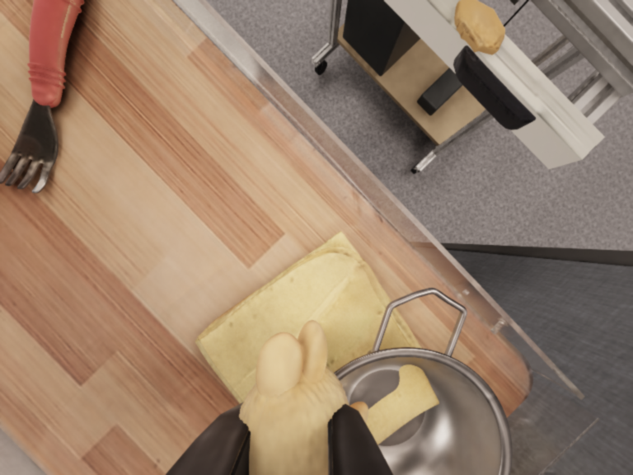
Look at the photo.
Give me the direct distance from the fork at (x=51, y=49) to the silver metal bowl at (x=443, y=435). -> about 30.5 centimetres
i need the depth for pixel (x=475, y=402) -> about 11.4 centimetres
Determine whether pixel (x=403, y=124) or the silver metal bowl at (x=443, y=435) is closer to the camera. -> the silver metal bowl at (x=443, y=435)
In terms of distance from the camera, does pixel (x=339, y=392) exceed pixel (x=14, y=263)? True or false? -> false
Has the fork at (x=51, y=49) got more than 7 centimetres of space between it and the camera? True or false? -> true
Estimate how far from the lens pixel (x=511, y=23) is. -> about 74.5 centimetres
